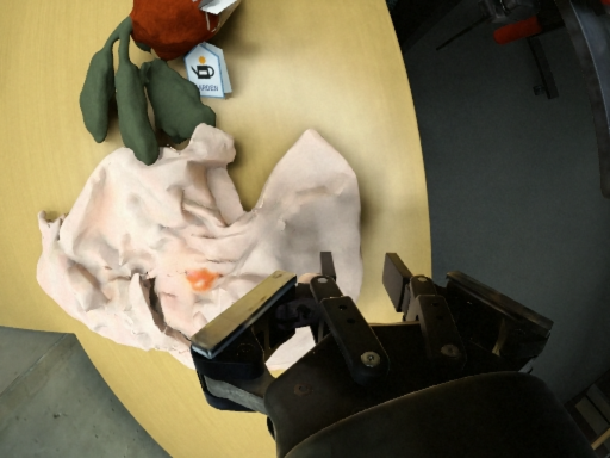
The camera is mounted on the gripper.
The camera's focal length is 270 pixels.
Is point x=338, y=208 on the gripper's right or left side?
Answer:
left
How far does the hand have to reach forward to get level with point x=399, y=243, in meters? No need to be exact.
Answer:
0.05m forward.
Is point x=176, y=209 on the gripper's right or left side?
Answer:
My answer: left.
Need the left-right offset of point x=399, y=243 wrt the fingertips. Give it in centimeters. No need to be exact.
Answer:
For point x=399, y=243: 4cm to the right.
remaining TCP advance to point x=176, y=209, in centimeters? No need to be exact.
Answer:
Around 1cm to go.
